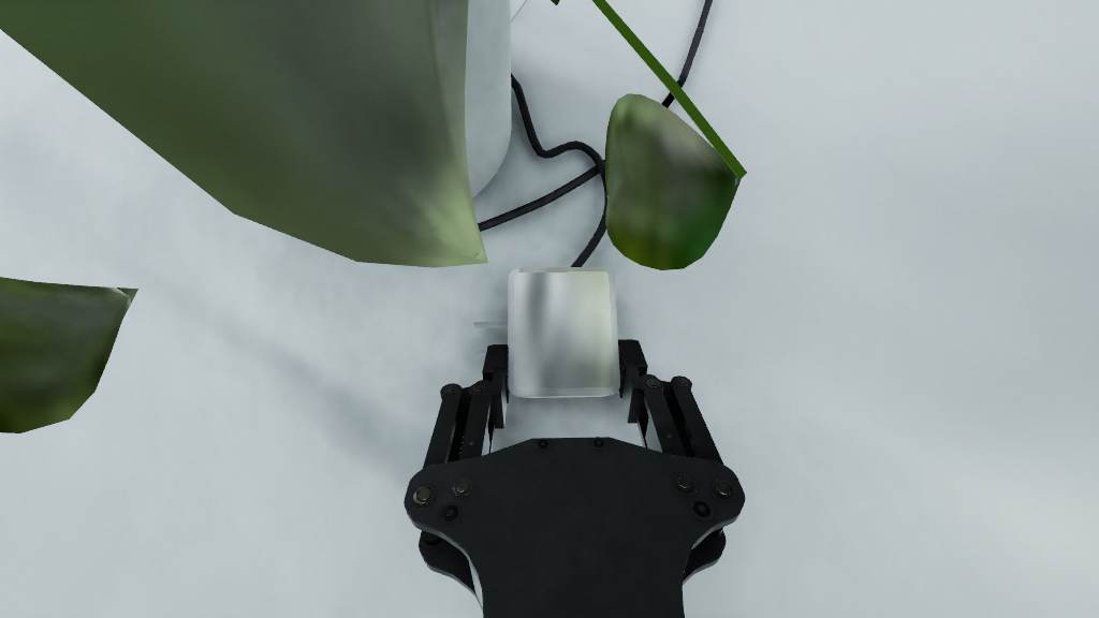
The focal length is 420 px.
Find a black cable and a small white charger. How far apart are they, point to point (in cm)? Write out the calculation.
Black cable: pixel (586, 148), depth ~ 21.8 cm
Small white charger: pixel (545, 336), depth ~ 16.9 cm
Difference across the image ~ 9.8 cm
Depth difference = 21.8 - 16.9 = 4.9 cm
Distance = sqrt(difference across the image**2 + depth difference**2) = sqrt(9.8**2 + 4.9**2) = 11.0 cm
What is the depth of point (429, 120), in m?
0.03
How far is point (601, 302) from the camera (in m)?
0.17
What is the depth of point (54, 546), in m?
0.18
